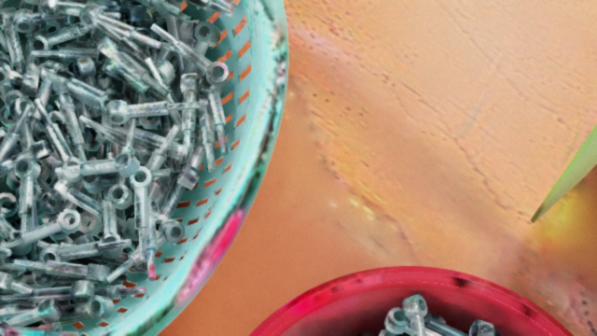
The camera's distance to the metal rod @ (x=50, y=228) comes out to 103.3 cm.
Measured from the camera, the spot at pixel (x=546, y=169) is 110.7 cm away.
The distance between the lens and the spot at pixel (x=287, y=247) is 108.4 cm.
Looking through the camera, the spot at pixel (x=543, y=8) is about 113.0 cm away.
From where the picture was taken, the spot at pixel (x=6, y=7) is about 110.3 cm away.
